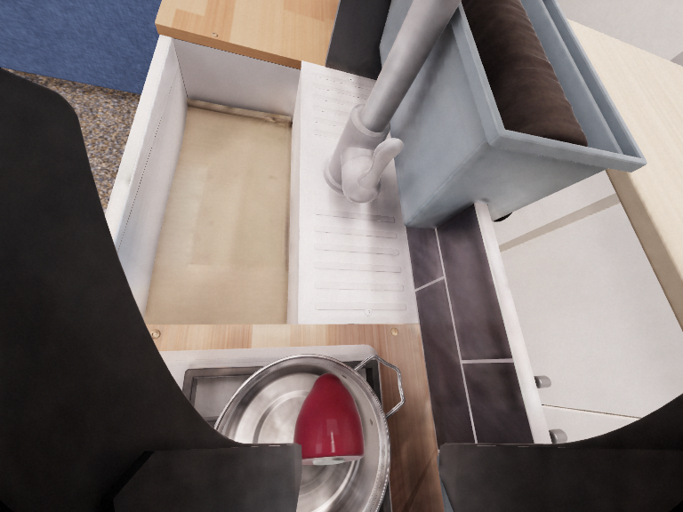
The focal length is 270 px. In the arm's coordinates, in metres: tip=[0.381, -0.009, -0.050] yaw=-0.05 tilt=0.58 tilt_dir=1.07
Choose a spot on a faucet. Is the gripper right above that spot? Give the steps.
Faucet: pixel (410, 59)
Where the gripper would land: (336, 430)
Offset right in the image ≈ 0.031 m
Offset up in the image ≈ 0.211 m
Image right, in the arm's axes = (cos(yaw), sin(yaw)) = (cos(-0.05), sin(-0.05)) = (0.999, -0.050)
Image up, in the arm's axes = (-sin(yaw), cos(yaw)) = (0.050, 0.999)
Move = offset right * image right + offset up * image up = 0.031 * (0.999, -0.050) + 0.211 * (0.050, 0.999) = (0.042, 0.209) m
New position = tip + move = (0.381, -0.009) + (0.042, 0.209) = (0.423, 0.200) m
Distance to move = sqrt(0.042^2 + 0.209^2) = 0.213 m
Lined up (within 0.02 m)? 0.213 >= 0.02, so no
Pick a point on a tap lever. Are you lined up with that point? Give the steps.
Tap lever: pixel (367, 184)
Where the gripper would land: (336, 430)
Offset right in the image ≈ 0.030 m
Offset up in the image ≈ 0.169 m
Image right, in the arm's axes = (cos(yaw), sin(yaw)) = (cos(-0.05), sin(-0.05)) = (0.999, -0.050)
Image up, in the arm's axes = (-sin(yaw), cos(yaw)) = (0.050, 0.999)
Move = offset right * image right + offset up * image up = 0.030 * (0.999, -0.050) + 0.169 * (0.050, 0.999) = (0.038, 0.167) m
New position = tip + move = (0.381, -0.009) + (0.038, 0.167) = (0.419, 0.158) m
Distance to move = sqrt(0.038^2 + 0.167^2) = 0.171 m
Lined up (within 0.02 m)? 0.171 >= 0.02, so no
